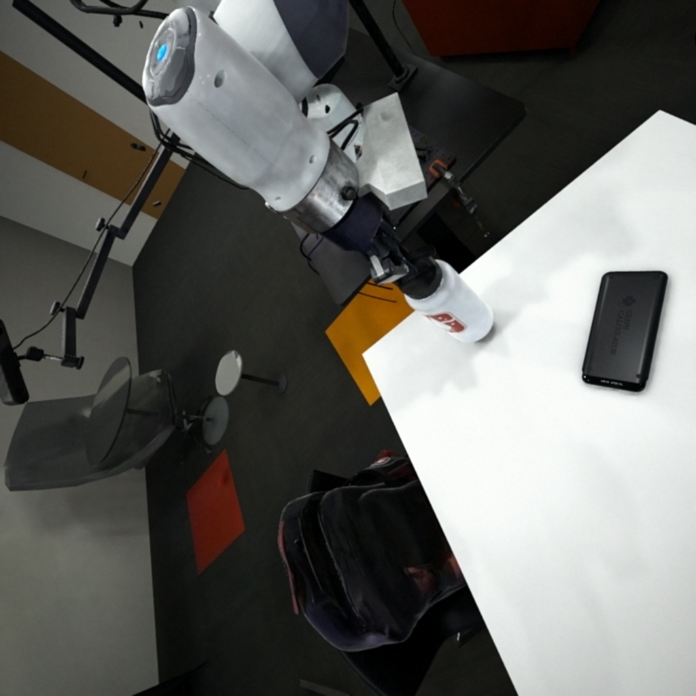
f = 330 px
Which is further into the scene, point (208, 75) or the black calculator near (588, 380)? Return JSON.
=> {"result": "black calculator near (588, 380)"}
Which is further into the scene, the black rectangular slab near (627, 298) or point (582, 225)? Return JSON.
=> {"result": "point (582, 225)"}
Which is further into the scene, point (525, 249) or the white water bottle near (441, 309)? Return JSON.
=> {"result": "point (525, 249)"}
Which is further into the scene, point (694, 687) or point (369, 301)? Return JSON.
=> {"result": "point (369, 301)"}
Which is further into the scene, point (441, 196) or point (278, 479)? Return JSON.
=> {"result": "point (278, 479)"}
